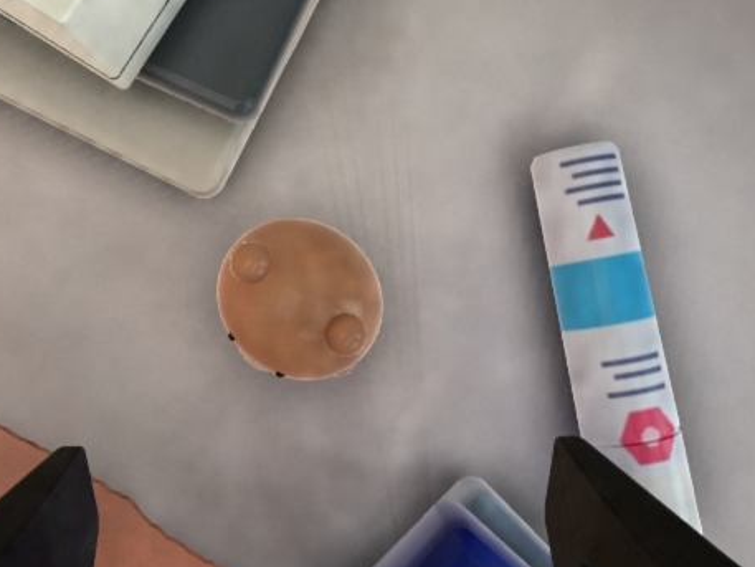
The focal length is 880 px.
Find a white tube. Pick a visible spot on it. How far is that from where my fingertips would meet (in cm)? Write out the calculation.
Where the fingertips would meet: pixel (320, 477), depth ≈ 11.1 cm
White tube: pixel (593, 194), depth ≈ 14.7 cm
Forward = object depth − fingertip depth = 14.7 − 11.1 = 3.6 cm
Right of the fingertips ≈ 4.6 cm
Down from the fingertips ≈ -3.8 cm
Distance = √(forward² + right² + down²) = √(3.6² + 4.6² + (-3.8)²) = 7.0 cm
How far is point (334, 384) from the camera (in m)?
0.16
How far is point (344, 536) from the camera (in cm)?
16.1
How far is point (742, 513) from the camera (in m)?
0.16
